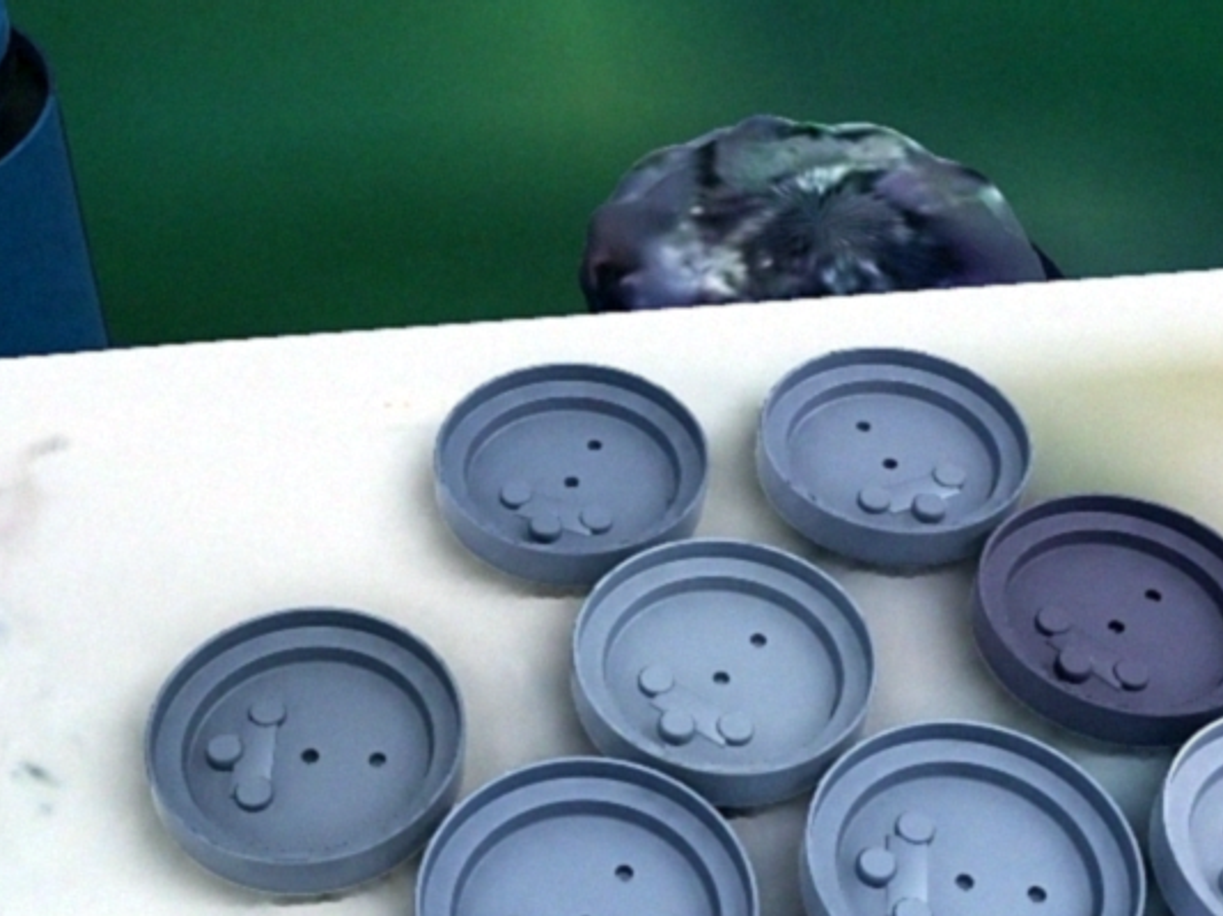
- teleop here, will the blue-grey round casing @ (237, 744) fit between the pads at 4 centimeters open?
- no
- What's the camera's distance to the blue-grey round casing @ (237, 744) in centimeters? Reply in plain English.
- About 36.8 centimeters.
